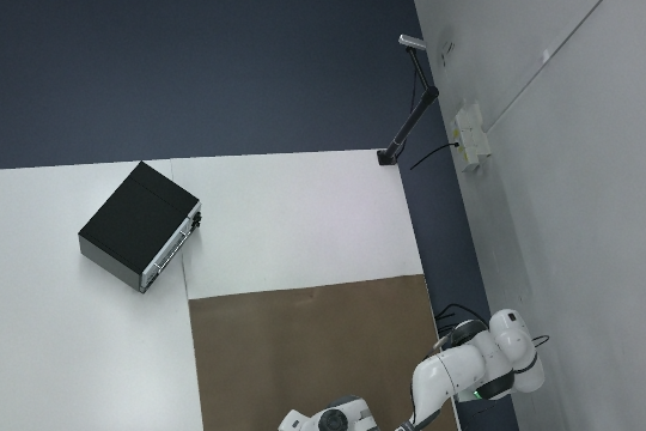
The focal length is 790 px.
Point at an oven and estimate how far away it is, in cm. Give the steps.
Pixel: (134, 226)
Opposite edges: (105, 270), (175, 184)
Apparent size = sqrt((175 - 105)^2 + (270 - 184)^2) = 111 px
True size: about 33.1 cm
Distance = focal length * true size / apparent size = 790 * 33.1 / 111 = 235.6 cm
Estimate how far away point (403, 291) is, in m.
2.637
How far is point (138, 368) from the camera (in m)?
2.318
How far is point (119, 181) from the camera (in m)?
2.518
